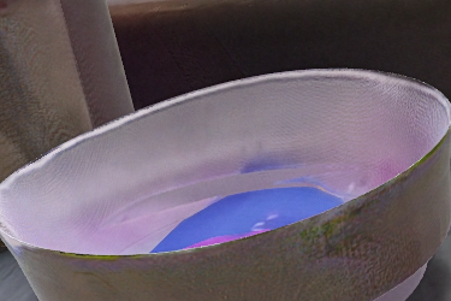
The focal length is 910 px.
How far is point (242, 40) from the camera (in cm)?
30.9
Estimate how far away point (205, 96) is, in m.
0.255
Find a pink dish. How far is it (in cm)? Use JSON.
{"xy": [291, 124], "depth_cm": 24.8}
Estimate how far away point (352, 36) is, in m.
0.286
